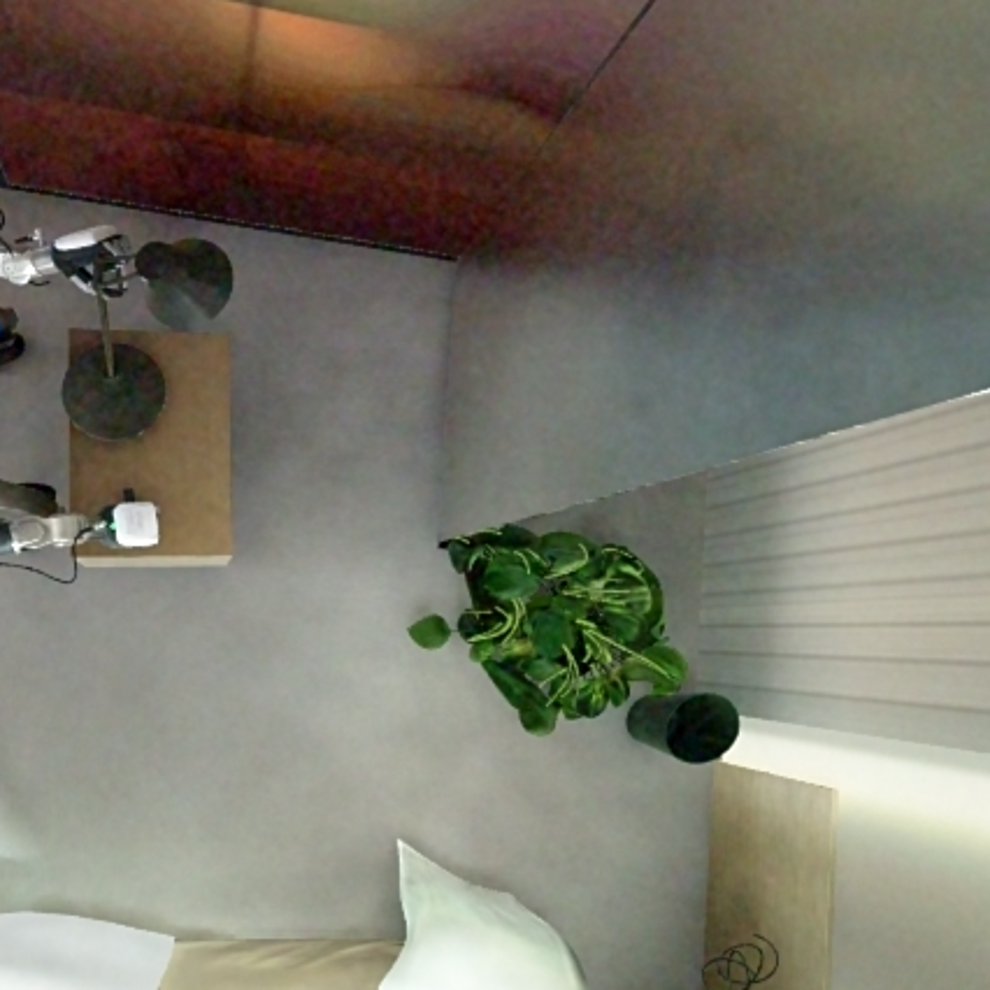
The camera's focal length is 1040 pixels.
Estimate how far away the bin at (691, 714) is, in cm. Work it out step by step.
Physical span ≈ 29.6 cm
Edges: (627, 728), (738, 728)
Apparent span = 738 - 627 = 111 px
Depth = focal length × physical span / apparent span = 1040 × 29.6 / 111 = 277.3 cm
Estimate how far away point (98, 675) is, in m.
2.544
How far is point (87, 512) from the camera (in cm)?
211.1
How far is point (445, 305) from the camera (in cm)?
278.5
